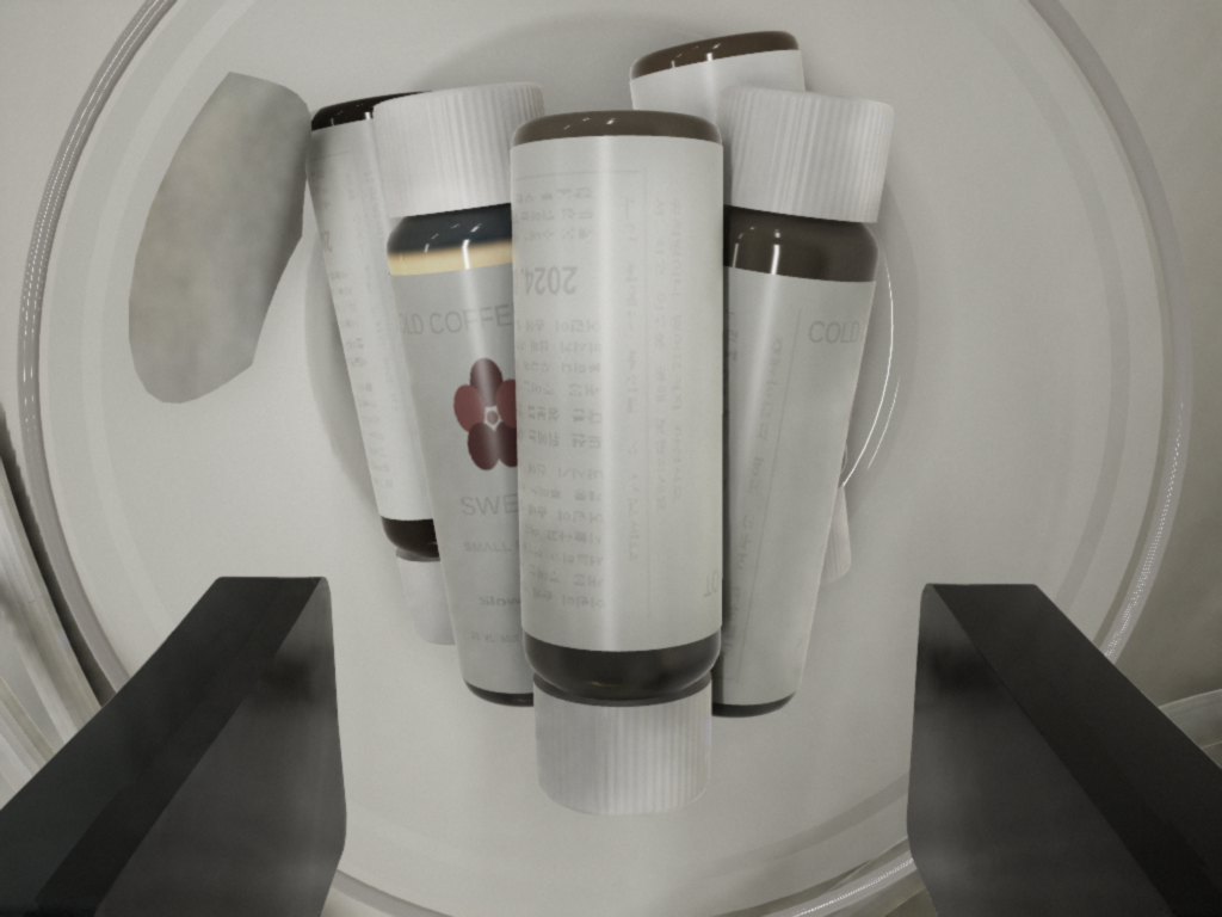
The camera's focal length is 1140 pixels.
- Give me the width of the small bottle at x=619, y=190, please. [cm] Format: JSON
- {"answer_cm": 2.3}
- How far away does the small bottle at x=619, y=190 sit from the point where this was shot? [cm] Format: JSON
- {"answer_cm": 11.8}
- Tell me the actual length of the small bottle at x=619, y=190. [cm] Format: JSON
- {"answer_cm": 7.7}
